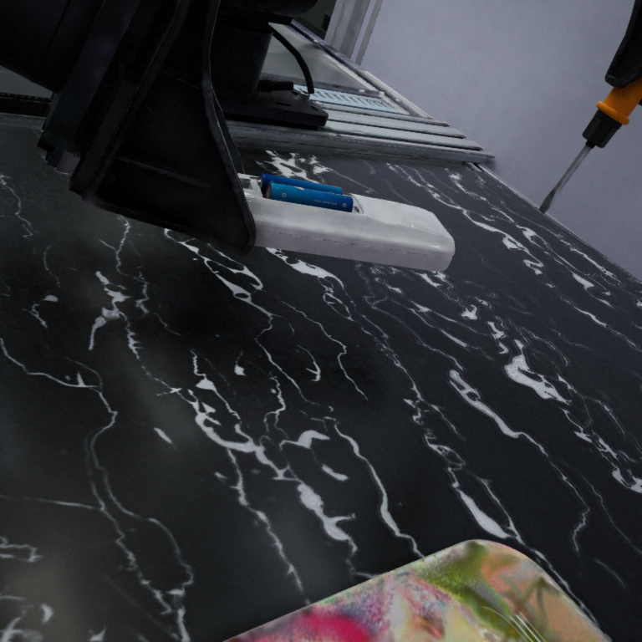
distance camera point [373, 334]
40 centimeters

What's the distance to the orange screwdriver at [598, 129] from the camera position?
39 centimeters

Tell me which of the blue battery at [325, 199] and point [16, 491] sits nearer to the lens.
Point [16, 491]

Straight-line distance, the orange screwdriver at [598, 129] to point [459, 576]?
25 centimeters

